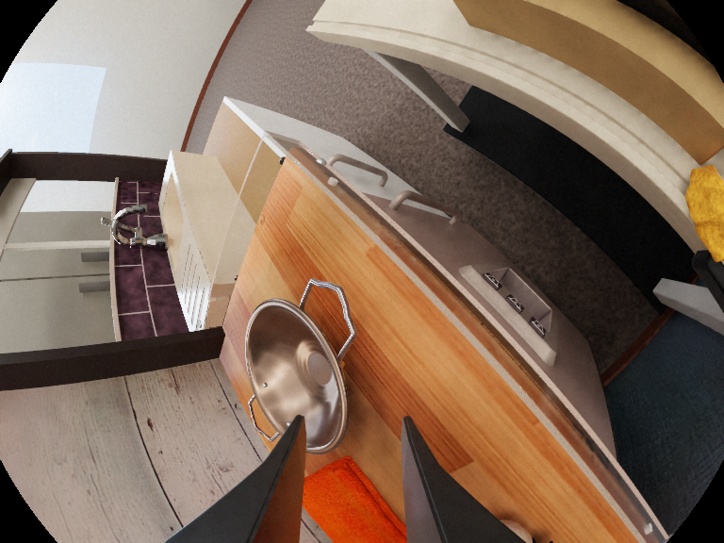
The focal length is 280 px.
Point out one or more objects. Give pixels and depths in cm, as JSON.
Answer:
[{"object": "silver metal container", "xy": [294, 351], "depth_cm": 19.0}]

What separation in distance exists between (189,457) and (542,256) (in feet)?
2.084

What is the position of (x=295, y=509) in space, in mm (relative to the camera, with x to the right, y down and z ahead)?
(-22, 79, 68)

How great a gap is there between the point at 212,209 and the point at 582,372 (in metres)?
0.498

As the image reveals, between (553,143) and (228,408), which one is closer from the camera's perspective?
(228,408)

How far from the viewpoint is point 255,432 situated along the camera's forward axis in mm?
256

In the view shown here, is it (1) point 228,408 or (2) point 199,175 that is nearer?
(1) point 228,408

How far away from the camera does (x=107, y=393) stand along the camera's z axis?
7.20 inches

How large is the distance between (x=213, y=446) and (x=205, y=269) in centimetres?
18.2

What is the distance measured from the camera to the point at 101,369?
0.593 ft

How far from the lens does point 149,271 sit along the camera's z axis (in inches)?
13.20

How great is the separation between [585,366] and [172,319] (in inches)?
20.99

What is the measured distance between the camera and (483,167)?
54.7cm

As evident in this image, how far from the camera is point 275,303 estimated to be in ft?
0.513

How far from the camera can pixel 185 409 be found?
0.752 feet

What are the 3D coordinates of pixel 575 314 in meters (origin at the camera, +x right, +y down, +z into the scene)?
(0.420, 0.084, 0.437)

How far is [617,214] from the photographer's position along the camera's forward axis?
0.309 meters

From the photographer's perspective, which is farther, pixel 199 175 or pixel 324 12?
pixel 199 175
